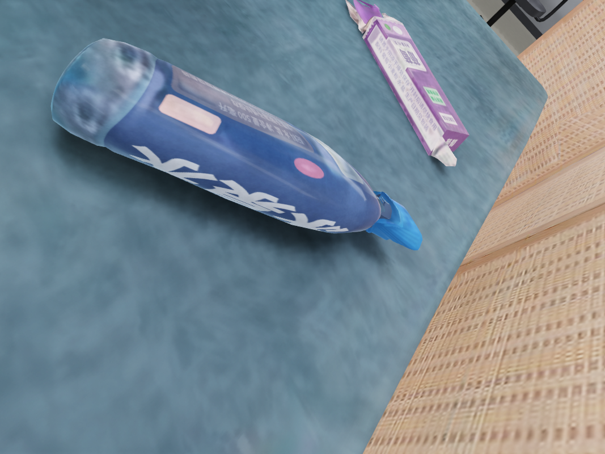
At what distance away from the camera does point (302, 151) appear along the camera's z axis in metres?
0.236

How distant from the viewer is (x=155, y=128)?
195 millimetres

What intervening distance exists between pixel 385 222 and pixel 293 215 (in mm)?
79

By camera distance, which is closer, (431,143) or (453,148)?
(431,143)

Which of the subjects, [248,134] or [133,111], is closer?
[133,111]

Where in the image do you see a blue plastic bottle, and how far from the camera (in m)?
(174,105), 0.201 m

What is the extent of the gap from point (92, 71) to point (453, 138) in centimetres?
40.3

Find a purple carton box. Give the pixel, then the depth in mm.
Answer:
(393,37), 492 mm

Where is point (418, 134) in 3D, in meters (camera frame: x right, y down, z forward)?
(0.141, -0.112, 0.452)

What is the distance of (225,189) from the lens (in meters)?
0.220

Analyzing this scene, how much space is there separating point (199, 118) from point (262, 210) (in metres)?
0.066

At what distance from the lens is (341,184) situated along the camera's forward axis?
0.800ft

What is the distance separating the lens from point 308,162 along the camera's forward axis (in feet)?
0.771

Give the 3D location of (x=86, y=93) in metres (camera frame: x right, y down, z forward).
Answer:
(-0.107, -0.066, 0.184)

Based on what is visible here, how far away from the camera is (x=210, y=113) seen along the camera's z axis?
21.1 cm

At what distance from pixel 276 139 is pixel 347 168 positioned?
0.179 feet

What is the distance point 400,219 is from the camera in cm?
28.0

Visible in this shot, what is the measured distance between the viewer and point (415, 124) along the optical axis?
455 millimetres
